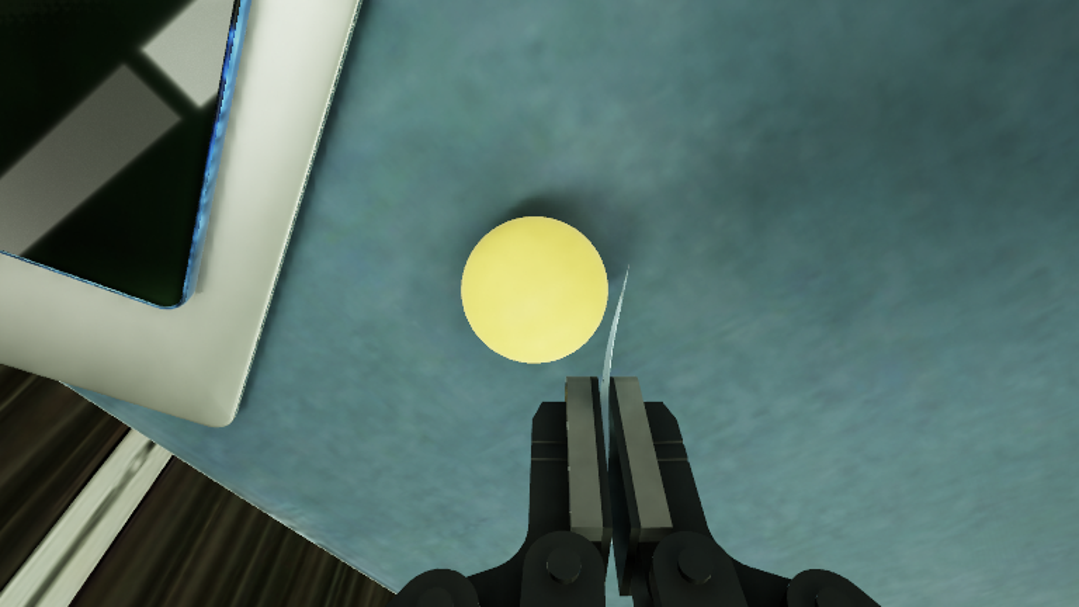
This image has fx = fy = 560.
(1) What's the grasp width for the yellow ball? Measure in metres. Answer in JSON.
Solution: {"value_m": 0.047}
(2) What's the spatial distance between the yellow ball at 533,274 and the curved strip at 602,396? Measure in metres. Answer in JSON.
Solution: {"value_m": 0.058}
